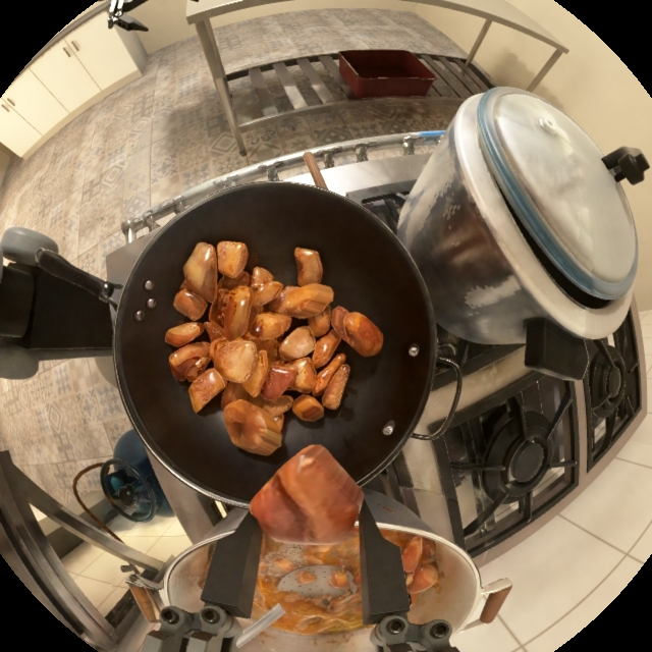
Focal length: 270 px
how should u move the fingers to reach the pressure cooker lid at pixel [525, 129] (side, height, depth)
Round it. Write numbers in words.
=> Right sixteen centimetres, up twenty-one centimetres, forward nine centimetres
